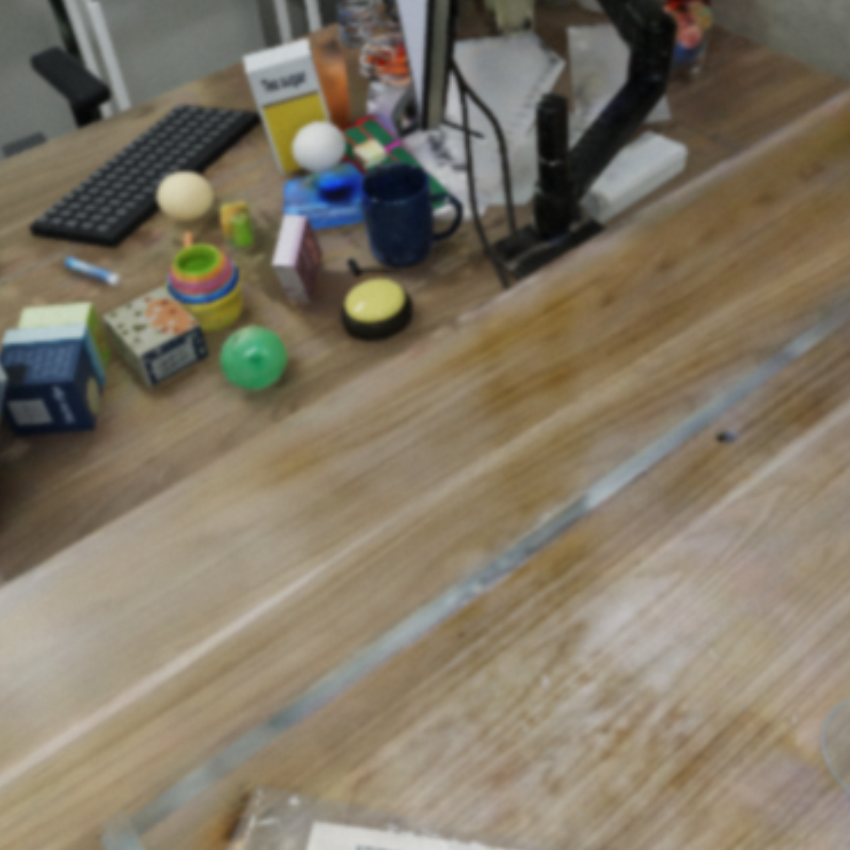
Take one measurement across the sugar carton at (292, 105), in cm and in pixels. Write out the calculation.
Real span ≈ 8.2 cm
Edges: (261, 115), (322, 97)
Span in the image = √((322 - 261)² + (115 - 97)²) = 64 px
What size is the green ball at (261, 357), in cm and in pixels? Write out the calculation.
Real span ≈ 6.9 cm
Edges: (220, 357), (285, 357)
Span in the image = 285 - 220 = 65 px
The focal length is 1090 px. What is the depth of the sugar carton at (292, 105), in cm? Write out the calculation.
Distance = focal length × real span / span in the image = 1090 × 8.2 / 64 = 139.7 cm
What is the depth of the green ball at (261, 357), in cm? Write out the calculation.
Distance = focal length × real span / span in the image = 1090 × 6.9 / 65 = 115.7 cm
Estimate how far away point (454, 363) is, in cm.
109.7
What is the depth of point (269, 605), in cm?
91.9
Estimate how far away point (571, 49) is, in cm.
161.6
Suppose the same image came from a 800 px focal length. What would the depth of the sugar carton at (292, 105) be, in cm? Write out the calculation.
Distance = focal length × real span / span in the image = 800 × 8.2 / 64 = 102.5 cm
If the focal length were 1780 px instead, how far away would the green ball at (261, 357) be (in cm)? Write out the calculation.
Distance = focal length × real span / span in the image = 1780 × 6.9 / 65 = 189.0 cm
